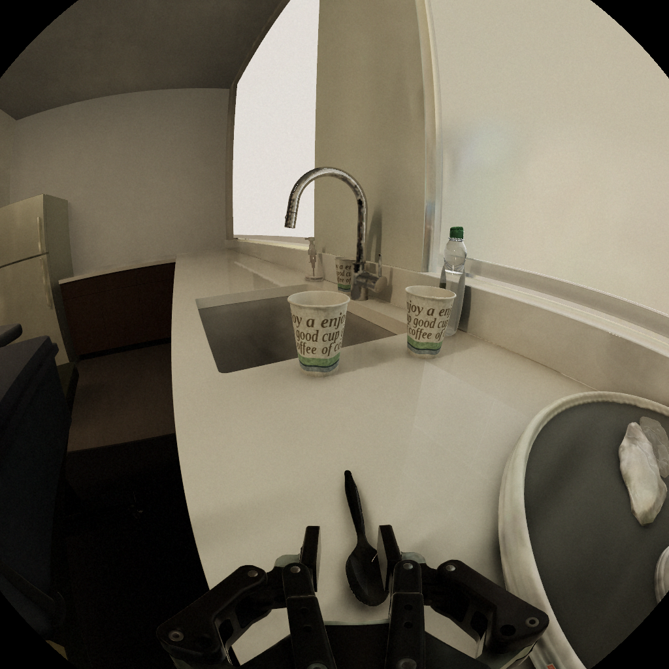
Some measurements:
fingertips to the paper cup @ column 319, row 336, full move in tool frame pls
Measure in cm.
Measured from the fingertips in the gripper's own frame, the paper cup @ column 319, row 336 lies 2.9 cm to the left, 13.4 cm up and 24.2 cm forward.
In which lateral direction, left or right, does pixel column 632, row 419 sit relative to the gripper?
Right, I think.
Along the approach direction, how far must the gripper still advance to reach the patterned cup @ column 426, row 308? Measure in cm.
About 29.0 cm, forward only.
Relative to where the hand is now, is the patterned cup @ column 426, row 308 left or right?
right
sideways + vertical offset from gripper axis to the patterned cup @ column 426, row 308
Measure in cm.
You'd move 13.6 cm to the right and 18.0 cm up.
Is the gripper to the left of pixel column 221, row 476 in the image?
no
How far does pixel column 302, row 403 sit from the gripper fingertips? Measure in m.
0.228 m from the fingertips.
